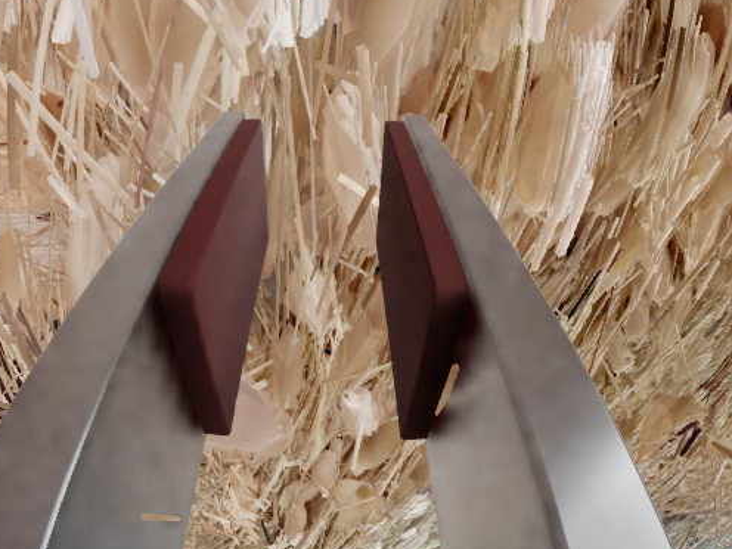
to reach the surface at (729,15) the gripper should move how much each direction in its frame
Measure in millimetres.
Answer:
144 millimeters to the right; 41 millimeters up; 60 millimeters forward
